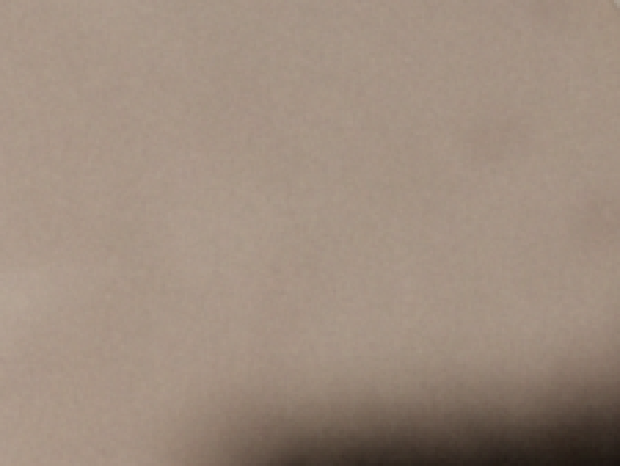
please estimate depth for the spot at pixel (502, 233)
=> The spot at pixel (502, 233) sits about 7.5 centimetres away.
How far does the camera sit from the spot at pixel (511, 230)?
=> Somewhere near 7.5 centimetres.
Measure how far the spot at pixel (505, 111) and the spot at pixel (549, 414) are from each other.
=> About 2.5 centimetres apart.
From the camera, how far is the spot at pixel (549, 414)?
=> Looks like 8.1 centimetres.
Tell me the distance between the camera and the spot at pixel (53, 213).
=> The depth is 6.1 centimetres.
